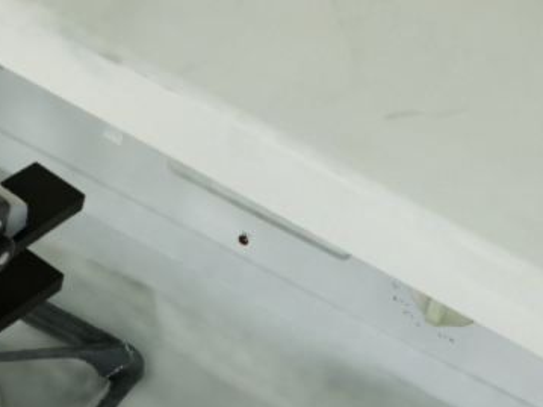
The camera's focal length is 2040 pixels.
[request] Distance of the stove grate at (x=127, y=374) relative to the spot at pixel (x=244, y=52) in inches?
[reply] approximately 28.6 inches
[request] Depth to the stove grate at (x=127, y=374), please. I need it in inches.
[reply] approximately 58.3 inches
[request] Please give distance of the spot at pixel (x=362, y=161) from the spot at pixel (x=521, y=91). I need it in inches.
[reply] approximately 2.6 inches
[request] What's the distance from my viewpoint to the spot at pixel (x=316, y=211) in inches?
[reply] approximately 30.7 inches
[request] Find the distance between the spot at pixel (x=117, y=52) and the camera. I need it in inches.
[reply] approximately 31.0 inches
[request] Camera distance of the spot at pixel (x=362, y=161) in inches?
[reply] approximately 30.0 inches
